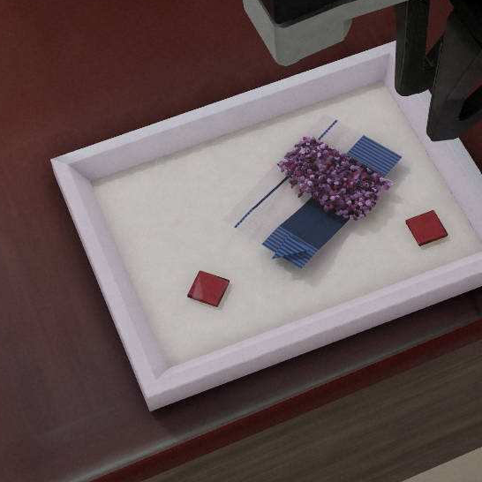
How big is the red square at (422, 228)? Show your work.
True span ≈ 1.5 cm
Opposite edges: (411, 233), (441, 222)
Span in pixels = √((441 - 411)² + (233 - 222)²) = 32 px
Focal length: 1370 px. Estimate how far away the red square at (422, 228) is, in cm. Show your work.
Distance from the camera = focal length · true span / span in pixels = 1370 · 1.5 / 32 = 64.2 cm
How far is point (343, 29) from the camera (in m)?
0.464
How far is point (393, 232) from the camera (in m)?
0.628
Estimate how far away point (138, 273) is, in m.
0.625
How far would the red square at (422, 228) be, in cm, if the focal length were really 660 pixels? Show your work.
Distance from the camera = focal length · true span / span in pixels = 660 · 1.5 / 32 = 30.9 cm
